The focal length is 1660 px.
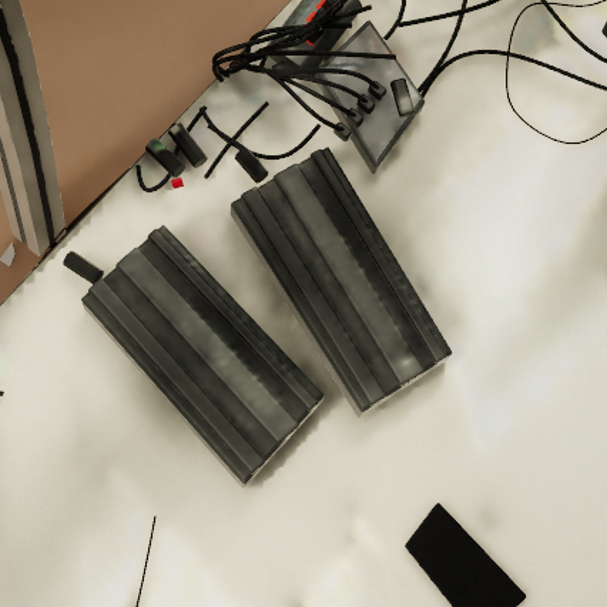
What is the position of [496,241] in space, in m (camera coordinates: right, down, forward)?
(0.203, -0.065, 1.750)

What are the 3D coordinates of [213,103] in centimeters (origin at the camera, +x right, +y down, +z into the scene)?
(-9.6, -21.2, 176.3)

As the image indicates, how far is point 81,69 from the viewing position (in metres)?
1.754

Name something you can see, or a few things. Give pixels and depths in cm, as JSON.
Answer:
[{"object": "power supply", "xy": [335, 291], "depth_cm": 167.8}, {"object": "phone", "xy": [442, 546], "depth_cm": 167.0}]

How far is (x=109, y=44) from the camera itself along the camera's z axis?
176.1 centimetres

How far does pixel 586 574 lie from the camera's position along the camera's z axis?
5.515 ft

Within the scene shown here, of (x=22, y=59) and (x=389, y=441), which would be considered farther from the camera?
(x=389, y=441)

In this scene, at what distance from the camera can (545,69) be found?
1795 mm

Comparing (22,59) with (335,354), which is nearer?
(22,59)

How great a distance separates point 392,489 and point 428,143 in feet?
1.214

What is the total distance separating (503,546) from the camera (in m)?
1.682

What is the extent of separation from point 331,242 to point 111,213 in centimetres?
23.5

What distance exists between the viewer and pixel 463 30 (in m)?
1.799

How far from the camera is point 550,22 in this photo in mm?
1807

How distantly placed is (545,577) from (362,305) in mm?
331

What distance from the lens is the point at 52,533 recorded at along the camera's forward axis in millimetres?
1656

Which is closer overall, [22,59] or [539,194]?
[22,59]

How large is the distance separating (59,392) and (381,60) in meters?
0.481
